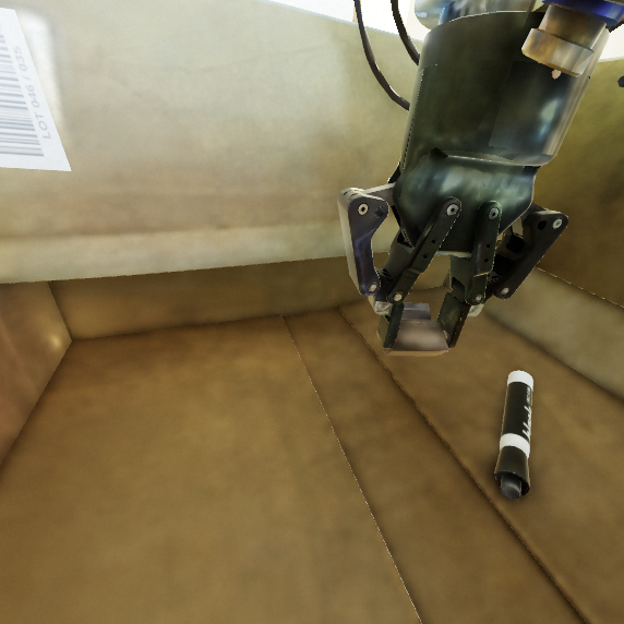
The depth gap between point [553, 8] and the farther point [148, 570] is 7.4 centimetres.
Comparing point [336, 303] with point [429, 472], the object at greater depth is point [336, 303].
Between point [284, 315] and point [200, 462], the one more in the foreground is point [200, 462].
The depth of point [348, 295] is 35.9 centimetres.
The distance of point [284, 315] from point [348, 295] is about 8.3 centimetres.
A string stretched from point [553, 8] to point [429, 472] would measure 21.8 centimetres.
